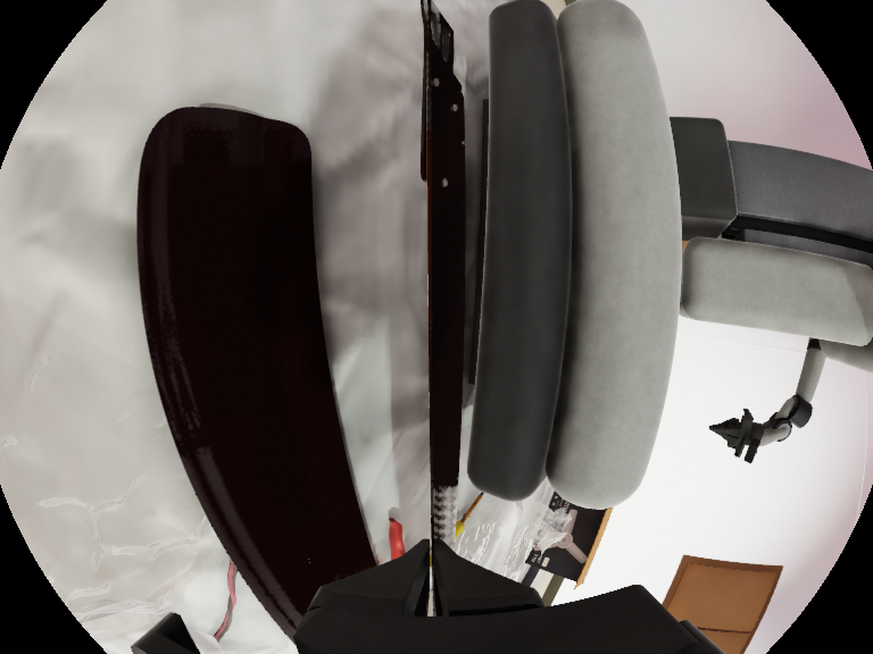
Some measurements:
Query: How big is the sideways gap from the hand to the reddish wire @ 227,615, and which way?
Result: left: 5.9 inches
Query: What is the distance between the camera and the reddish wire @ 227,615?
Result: 5.0 inches
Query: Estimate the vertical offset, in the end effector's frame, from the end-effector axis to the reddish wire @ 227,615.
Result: down: 4.5 inches
